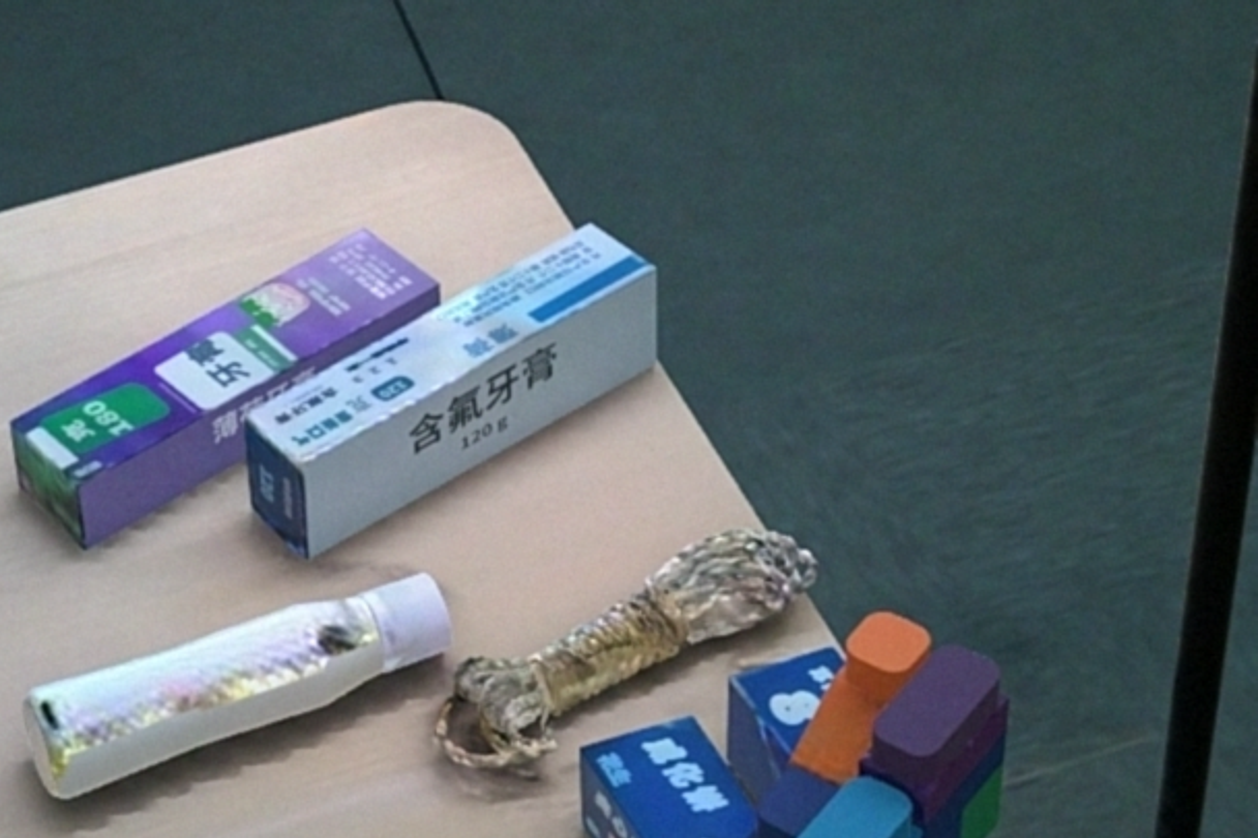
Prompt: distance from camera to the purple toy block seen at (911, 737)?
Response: 158cm.

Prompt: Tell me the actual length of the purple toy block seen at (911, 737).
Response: 7cm.

